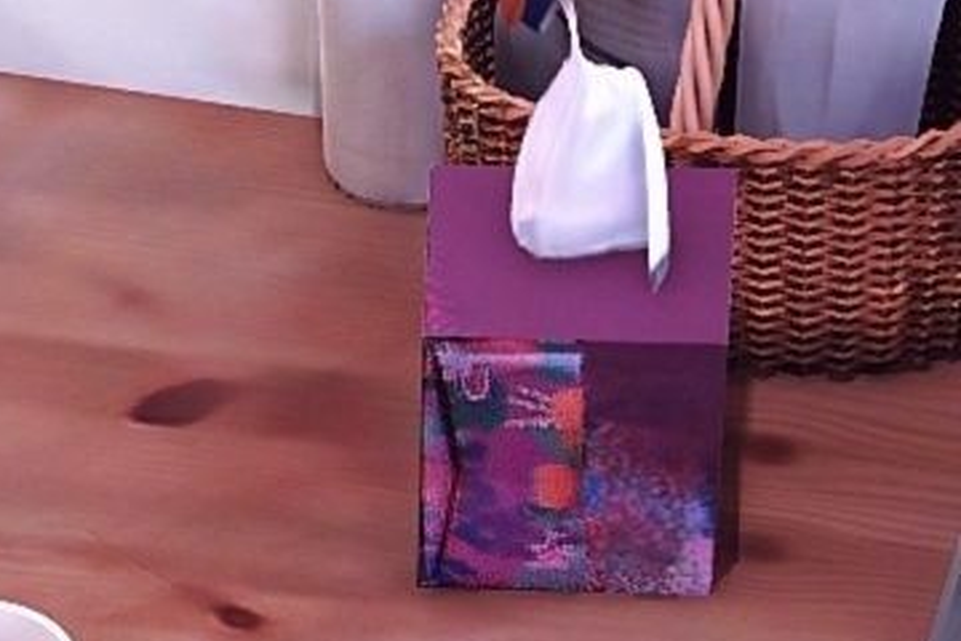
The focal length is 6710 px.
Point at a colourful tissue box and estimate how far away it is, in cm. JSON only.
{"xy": [535, 388], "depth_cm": 250.2}
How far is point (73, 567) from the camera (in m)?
2.59
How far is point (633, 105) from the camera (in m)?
2.49
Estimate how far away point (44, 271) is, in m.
2.74
